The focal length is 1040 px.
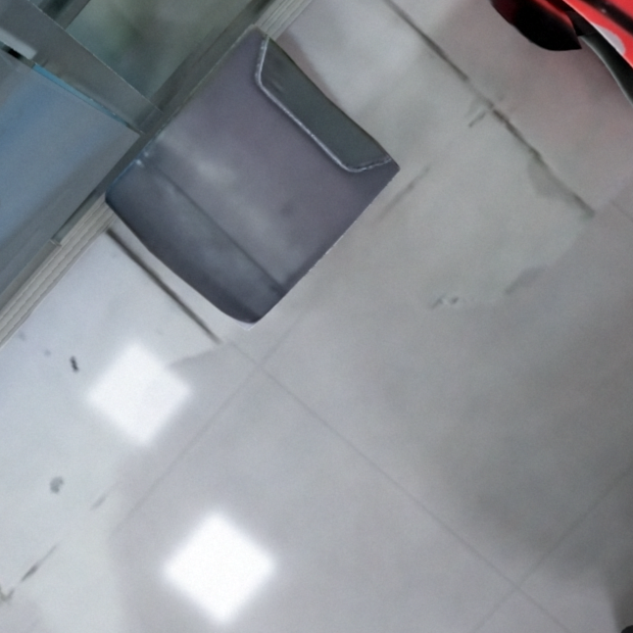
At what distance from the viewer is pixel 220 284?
0.720 meters

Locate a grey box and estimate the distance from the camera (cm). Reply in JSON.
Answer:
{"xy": [207, 175], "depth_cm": 71.2}

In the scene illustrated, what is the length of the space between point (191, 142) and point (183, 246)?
0.231 ft

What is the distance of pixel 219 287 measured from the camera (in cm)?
72.1

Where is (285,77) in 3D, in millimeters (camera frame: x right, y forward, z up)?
(-22, 706, 160)

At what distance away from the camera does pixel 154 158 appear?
0.711m

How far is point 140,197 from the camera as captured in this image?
714mm

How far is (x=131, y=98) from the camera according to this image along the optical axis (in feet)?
2.148

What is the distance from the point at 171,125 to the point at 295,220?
0.347 ft

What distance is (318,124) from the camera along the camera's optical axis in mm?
709

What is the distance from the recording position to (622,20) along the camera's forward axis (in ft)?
2.135

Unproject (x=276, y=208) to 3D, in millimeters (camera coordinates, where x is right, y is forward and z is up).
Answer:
(-28, 714, 74)

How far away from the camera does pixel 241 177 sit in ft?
2.336
